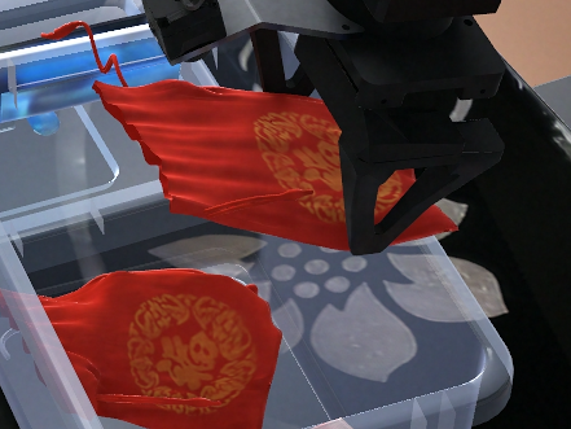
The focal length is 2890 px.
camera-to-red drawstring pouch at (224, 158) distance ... 118.7 centimeters
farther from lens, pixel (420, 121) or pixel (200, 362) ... pixel (200, 362)
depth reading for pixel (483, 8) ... 113.2 centimeters
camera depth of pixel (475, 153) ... 114.8 centimeters
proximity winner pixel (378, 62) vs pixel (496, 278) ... pixel (378, 62)
